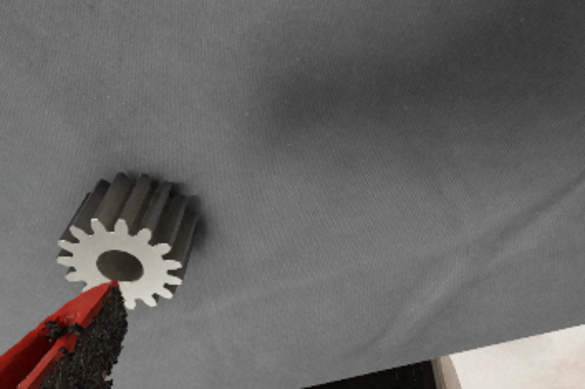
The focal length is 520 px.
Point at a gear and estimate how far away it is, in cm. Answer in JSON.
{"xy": [125, 224], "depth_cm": 16.3}
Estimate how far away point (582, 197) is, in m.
0.183
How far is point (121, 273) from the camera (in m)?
0.182
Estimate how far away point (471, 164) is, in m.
0.177
